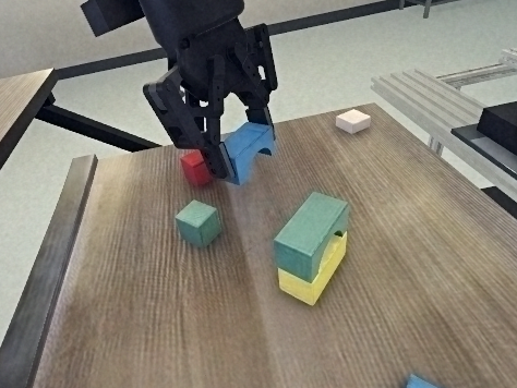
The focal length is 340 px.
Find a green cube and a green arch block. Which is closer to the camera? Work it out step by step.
Green cube: at (203, 222), depth ≈ 30.9 cm
Green arch block: at (315, 219), depth ≈ 24.6 cm
Compare the depths: 24.6 < 30.9
Closer to the camera: green arch block
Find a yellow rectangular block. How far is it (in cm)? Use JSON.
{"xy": [303, 289], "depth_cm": 25.3}
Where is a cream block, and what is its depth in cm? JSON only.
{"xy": [359, 120], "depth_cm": 42.8}
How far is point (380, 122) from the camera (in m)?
0.445
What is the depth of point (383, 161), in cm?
38.1
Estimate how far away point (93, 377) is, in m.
0.245
